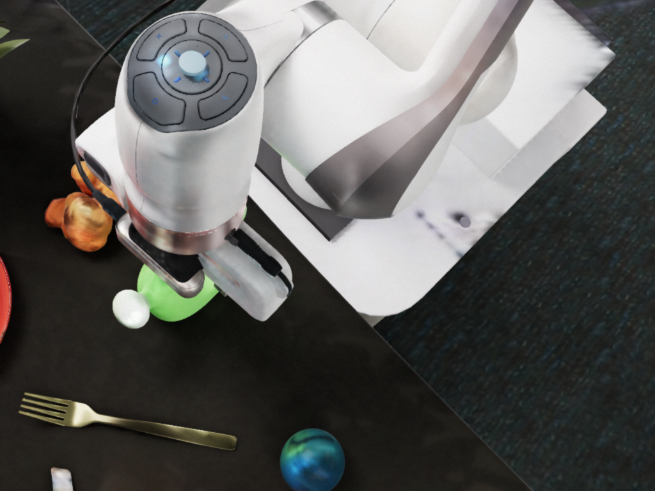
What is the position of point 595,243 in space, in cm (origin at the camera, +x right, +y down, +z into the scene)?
(59.3, -0.4, 153.3)

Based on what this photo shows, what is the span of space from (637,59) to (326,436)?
1483 millimetres

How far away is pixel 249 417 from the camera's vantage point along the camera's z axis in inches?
27.81

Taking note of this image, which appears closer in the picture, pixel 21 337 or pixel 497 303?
pixel 21 337

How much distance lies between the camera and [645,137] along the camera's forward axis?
1665 mm

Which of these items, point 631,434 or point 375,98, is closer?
point 375,98

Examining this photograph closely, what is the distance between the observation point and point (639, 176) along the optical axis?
1622 millimetres

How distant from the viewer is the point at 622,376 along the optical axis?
56.54 inches

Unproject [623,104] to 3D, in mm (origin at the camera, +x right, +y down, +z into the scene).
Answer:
(718, -342, 1685)

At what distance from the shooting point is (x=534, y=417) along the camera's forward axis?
136.6 centimetres

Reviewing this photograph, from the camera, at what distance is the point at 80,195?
71.1 cm

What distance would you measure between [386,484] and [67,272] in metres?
0.39

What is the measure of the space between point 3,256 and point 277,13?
444mm

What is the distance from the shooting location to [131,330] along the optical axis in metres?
0.71

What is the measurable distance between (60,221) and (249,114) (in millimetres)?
413

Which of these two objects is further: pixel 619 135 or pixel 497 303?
pixel 619 135

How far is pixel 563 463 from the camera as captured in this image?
4.417 feet
